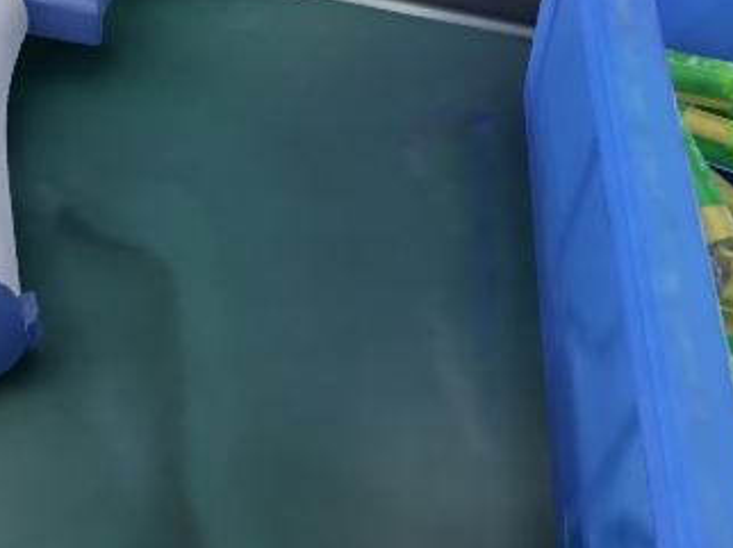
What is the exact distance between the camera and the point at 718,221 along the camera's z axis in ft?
0.609

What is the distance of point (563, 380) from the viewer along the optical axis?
0.561 feet

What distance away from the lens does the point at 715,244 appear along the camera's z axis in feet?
0.609

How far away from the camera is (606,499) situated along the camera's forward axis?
5.44 inches

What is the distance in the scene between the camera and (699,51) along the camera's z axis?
8.75 inches

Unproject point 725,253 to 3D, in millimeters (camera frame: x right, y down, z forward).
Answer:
(65, -4, 179)

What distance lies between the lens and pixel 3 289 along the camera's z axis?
156mm

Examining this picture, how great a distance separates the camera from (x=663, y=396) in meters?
0.096

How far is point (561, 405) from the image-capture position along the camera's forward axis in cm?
17.2

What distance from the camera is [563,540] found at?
163 millimetres
